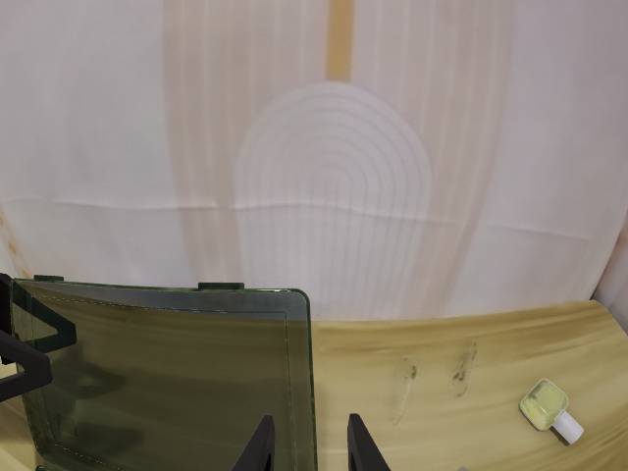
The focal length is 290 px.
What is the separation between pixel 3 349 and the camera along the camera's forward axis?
0.241ft

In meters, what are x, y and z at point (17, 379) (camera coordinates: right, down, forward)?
(-0.145, 0.070, 0.076)

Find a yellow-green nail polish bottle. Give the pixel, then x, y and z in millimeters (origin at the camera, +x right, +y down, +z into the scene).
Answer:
(554, 401), at (191, 132, 148)

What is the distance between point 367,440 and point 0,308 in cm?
24.2

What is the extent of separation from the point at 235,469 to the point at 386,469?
0.142ft

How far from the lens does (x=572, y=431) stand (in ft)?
0.409

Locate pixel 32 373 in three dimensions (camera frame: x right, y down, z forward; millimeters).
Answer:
(-137, 67, 83)

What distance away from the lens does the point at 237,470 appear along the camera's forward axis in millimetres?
64

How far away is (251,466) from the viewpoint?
66 millimetres

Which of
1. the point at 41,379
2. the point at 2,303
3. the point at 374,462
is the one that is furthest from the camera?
the point at 2,303

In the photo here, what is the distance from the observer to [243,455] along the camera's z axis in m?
0.071

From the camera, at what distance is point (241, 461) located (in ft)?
0.223

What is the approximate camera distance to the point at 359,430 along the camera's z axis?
0.083 metres

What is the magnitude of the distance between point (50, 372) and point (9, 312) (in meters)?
0.094

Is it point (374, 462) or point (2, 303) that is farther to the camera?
point (2, 303)

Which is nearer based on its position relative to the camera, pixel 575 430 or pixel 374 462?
pixel 374 462

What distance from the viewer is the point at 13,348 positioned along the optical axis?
0.255ft
